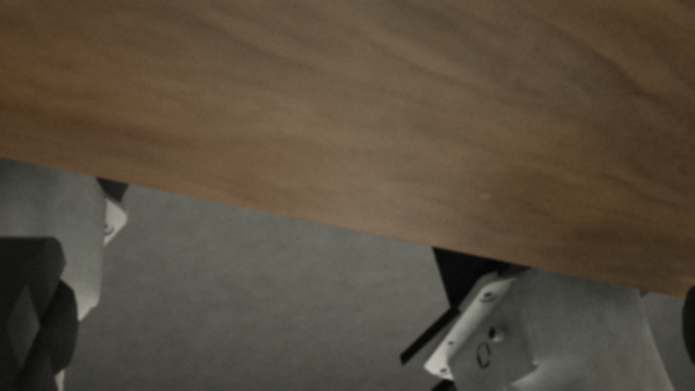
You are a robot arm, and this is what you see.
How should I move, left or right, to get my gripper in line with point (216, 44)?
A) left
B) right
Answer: A)
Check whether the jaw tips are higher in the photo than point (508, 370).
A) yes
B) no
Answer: A)
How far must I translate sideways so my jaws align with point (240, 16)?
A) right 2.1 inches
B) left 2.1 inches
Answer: B)
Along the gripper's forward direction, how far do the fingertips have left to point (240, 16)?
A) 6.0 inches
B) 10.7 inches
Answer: B)
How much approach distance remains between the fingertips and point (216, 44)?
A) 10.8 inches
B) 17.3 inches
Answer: A)
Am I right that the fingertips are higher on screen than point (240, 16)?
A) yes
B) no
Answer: B)
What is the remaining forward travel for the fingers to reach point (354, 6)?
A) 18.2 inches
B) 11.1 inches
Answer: B)
